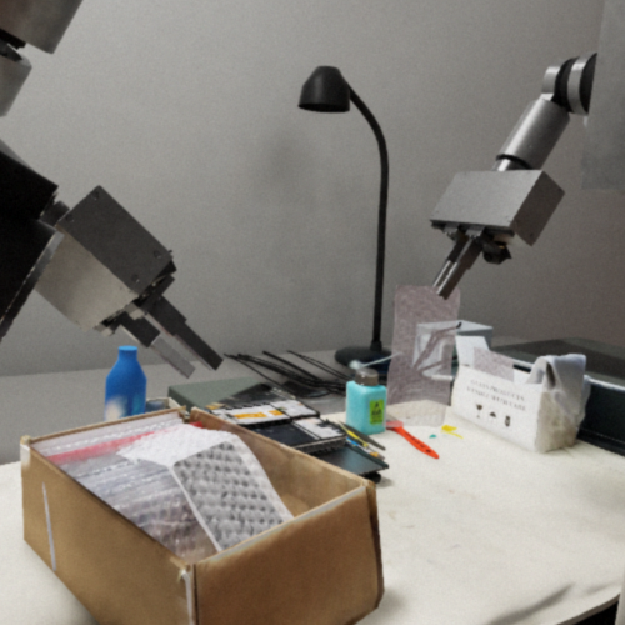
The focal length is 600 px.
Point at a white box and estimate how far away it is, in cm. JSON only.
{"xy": [528, 423], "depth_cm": 90.9}
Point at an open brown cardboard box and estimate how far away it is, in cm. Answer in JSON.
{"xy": [280, 578], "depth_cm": 43.9}
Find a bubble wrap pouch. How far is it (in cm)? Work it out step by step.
Location: (421, 314)
Opposite edges: (416, 426), (427, 285)
Span in pixels = sqrt((427 - 416)^2 + (426 - 285)^2) = 141 px
True span ≈ 17.1 cm
Depth = focal length * true span / span in pixels = 600 * 17.1 / 141 = 72.8 cm
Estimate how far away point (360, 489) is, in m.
0.52
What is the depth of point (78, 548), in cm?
49.1
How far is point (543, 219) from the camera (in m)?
0.65
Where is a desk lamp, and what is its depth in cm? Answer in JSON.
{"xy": [329, 85], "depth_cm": 120.2}
